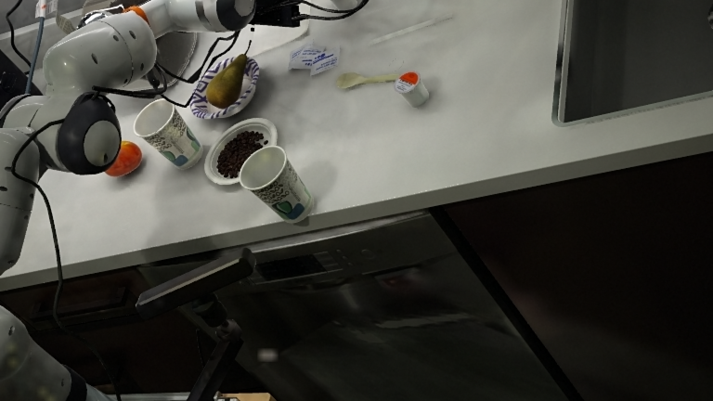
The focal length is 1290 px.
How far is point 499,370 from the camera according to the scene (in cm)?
245.2

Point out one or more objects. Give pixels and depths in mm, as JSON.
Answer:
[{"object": "white plate", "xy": [217, 147], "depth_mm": 2347}, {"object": "thin stir stick", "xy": [441, 19], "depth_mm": 2273}, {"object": "paper cup", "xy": [262, 171], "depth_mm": 2132}, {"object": "green pear", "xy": [230, 77], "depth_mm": 2382}]

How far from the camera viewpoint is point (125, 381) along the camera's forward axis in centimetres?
273.2

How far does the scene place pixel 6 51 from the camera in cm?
282.6

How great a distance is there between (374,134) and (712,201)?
22.25 inches

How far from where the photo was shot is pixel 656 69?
2133 mm

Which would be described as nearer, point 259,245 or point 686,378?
point 259,245

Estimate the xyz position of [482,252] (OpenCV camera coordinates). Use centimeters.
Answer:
(21.0, 8.6, 215.7)

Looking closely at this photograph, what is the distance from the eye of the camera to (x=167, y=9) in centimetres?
219.3

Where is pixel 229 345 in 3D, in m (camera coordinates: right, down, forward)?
(-0.174, 0.200, 1.777)

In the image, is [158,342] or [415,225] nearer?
[415,225]

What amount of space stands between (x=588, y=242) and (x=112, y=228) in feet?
2.848

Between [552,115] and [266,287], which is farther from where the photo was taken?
[266,287]

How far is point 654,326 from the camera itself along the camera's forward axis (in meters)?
2.256

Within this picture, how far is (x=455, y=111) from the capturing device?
6.938 feet

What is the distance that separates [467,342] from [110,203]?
2.341ft

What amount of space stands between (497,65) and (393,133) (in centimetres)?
20.5

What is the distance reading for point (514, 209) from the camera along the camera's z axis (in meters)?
2.051
